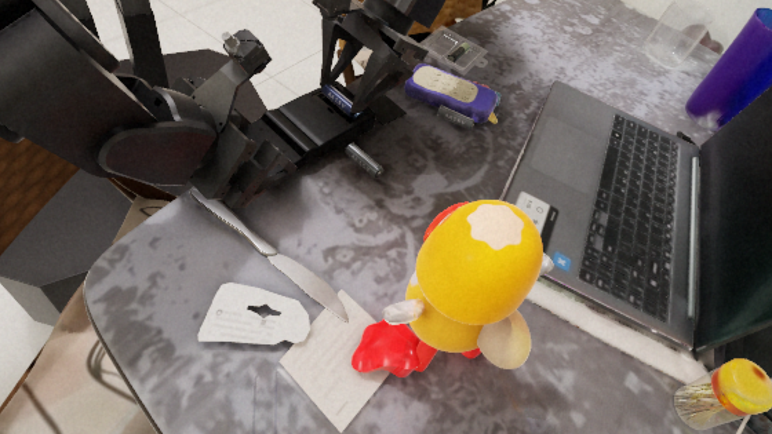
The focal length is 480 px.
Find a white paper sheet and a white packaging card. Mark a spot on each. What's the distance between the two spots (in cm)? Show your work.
White paper sheet: pixel (321, 354), depth ≈ 40.0 cm
White packaging card: pixel (247, 324), depth ≈ 39.5 cm
Difference across the image ≈ 6.6 cm
Depth difference = 40.0 − 39.5 = 0.5 cm
Straight-line distance = √(difference across the image² + depth difference²) = √(6.6² + 0.5²) = 6.6 cm
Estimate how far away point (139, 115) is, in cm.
33.1
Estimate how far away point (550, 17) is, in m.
0.893
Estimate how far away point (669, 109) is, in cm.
79.7
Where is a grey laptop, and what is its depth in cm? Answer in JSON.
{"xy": [761, 200], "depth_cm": 52.0}
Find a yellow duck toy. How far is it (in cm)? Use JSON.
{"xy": [496, 254], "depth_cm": 27.6}
